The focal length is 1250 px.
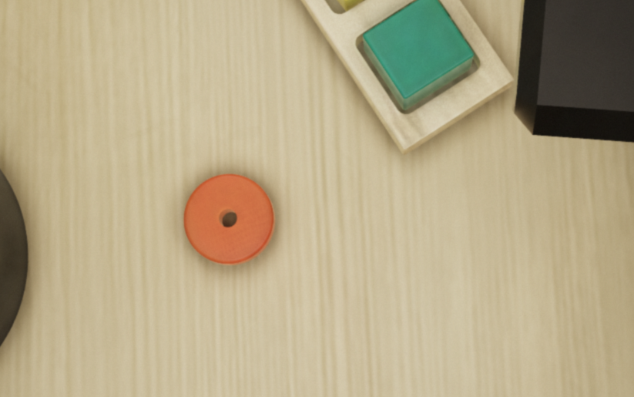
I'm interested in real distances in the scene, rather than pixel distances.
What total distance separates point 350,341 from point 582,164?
0.121 meters

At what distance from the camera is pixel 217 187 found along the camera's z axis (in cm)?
51.5

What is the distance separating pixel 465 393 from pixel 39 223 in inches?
7.54

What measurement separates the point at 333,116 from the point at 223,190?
0.057m

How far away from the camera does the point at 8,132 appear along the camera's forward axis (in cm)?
53.5

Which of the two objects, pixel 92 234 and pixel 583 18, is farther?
pixel 92 234

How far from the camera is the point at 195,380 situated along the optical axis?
0.516 m

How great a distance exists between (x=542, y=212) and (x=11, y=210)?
0.718 feet

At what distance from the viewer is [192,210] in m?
0.515

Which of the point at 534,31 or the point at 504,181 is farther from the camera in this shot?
the point at 504,181

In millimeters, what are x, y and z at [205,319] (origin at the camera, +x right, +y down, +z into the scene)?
(-46, 50, 519)

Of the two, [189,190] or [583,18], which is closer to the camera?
[583,18]

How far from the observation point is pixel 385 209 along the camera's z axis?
0.521m

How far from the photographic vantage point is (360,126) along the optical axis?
0.526 metres

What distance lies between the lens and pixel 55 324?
0.523 metres

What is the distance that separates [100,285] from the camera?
524 mm

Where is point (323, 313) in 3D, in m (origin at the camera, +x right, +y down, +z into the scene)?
(0.003, 0.047, 0.517)
